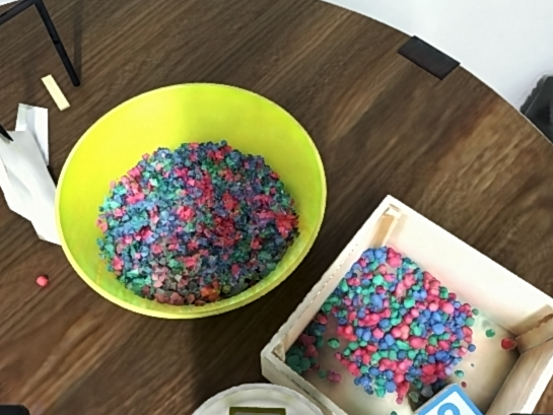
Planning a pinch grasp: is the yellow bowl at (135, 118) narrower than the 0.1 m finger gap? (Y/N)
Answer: N.
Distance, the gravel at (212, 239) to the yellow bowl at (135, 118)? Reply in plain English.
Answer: Looks like 0.106 m.
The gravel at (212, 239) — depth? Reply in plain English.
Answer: 0.359 m.
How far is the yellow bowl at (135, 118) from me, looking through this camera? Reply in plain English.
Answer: Looks like 0.372 m.
